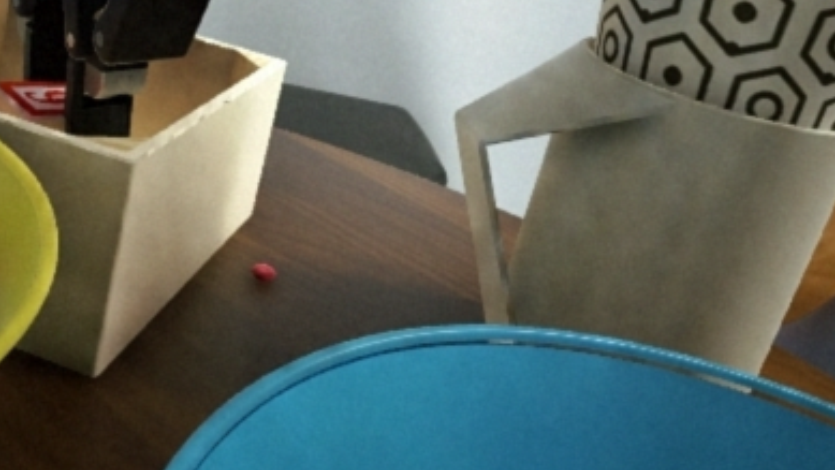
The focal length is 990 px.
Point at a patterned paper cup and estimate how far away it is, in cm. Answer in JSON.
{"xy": [715, 13], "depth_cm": 24.5}
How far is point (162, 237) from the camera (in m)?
0.277
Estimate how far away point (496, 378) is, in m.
0.188
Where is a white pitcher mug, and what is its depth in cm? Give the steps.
Pixel: (718, 194)
Edge pixels: (459, 155), (808, 263)
Apparent size = sqrt((808 - 459)^2 + (263 - 155)^2) = 365 px
Physical size ≈ 9.7 cm
Depth = focal length * physical size / apparent size = 990 * 9.7 / 365 = 26.3 cm
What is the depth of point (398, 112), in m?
1.637
